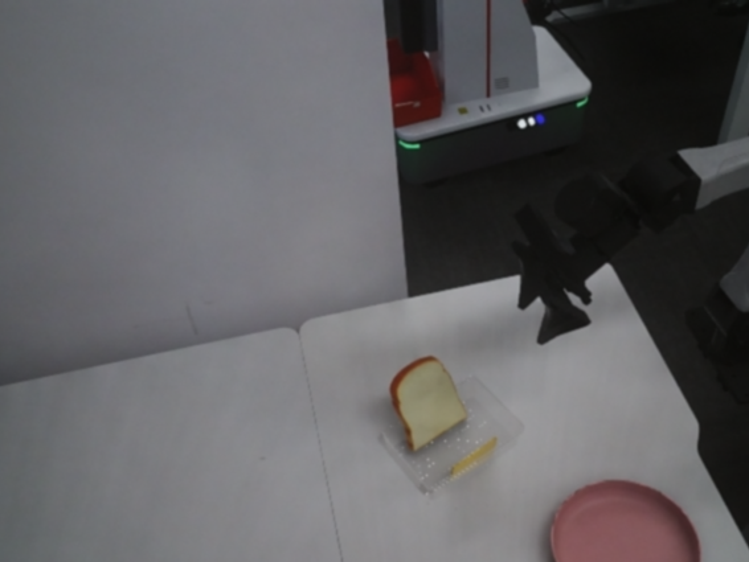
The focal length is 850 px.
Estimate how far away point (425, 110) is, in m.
2.71
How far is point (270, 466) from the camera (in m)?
1.40
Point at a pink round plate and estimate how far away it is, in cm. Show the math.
Pixel: (598, 538)
Edges: (552, 548), (701, 548)
Size in pixels = 701 - 552 = 149 px
Physical size ≈ 20.7 cm
Depth = focal length × physical size / size in pixels = 850 × 20.7 / 149 = 118.1 cm
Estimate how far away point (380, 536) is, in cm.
129.7
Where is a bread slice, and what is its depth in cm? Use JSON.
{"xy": [440, 401], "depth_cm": 137.0}
